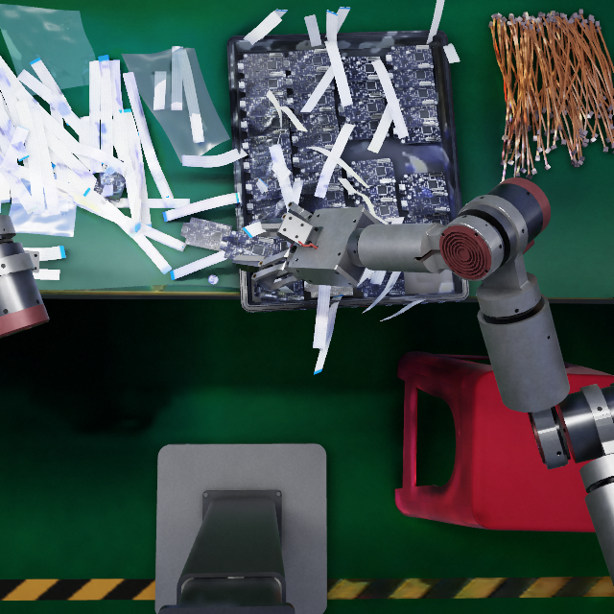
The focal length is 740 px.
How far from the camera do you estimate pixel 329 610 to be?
187.2cm

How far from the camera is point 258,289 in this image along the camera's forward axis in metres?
1.072

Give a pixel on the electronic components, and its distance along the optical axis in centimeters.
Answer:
[262, 118], 110.5 centimeters

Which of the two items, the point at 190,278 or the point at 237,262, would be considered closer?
the point at 237,262

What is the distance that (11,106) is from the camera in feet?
3.565

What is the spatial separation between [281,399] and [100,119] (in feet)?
3.275

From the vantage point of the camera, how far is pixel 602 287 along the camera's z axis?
3.701 ft

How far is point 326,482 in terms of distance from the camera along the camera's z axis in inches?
75.05

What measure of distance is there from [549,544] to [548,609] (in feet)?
0.537

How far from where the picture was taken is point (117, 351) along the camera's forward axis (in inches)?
75.07

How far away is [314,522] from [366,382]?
37.9 centimetres

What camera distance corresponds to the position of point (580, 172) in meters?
1.146

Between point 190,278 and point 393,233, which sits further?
point 190,278

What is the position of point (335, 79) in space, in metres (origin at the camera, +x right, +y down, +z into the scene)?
(0.043, -0.348, 1.132)

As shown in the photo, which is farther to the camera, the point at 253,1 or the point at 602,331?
the point at 602,331

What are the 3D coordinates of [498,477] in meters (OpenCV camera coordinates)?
(0.372, 0.331, 1.440)

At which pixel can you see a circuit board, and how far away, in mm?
(205, 232), 1087 mm

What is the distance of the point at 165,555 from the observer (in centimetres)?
181.4

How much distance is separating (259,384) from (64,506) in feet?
1.880

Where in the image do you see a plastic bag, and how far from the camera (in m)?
(24,224), 1.078 m
